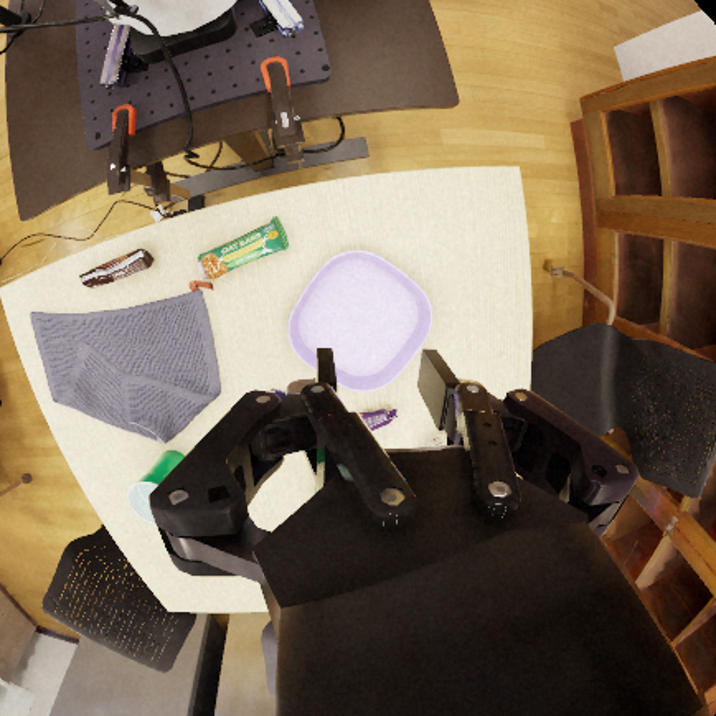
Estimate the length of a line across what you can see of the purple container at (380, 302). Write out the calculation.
Actual span ≈ 18.4 cm
Edge pixels: (307, 286), (413, 357)
Span in pixels = √((413 - 307)² + (357 - 286)²) = 128 px
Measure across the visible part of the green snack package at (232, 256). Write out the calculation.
Actual span ≈ 12.8 cm
Edge pixels: (201, 272), (285, 230)
Span in pixels = √((285 - 201)² + (272 - 230)²) = 94 px
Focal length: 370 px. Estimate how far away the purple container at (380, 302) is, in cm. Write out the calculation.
Depth = focal length × actual span / span in pixels = 370 × 18.4 / 128 = 53.2 cm
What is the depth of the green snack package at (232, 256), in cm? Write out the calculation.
Depth = focal length × actual span / span in pixels = 370 × 12.8 / 94 = 50.4 cm
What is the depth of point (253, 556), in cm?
7.2
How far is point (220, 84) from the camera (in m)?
0.312
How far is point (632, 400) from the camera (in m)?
0.803
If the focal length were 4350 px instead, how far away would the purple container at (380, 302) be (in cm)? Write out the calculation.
Depth = focal length × actual span / span in pixels = 4350 × 18.4 / 128 = 625.3 cm
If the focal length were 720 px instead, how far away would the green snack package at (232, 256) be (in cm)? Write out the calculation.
Depth = focal length × actual span / span in pixels = 720 × 12.8 / 94 = 98.0 cm
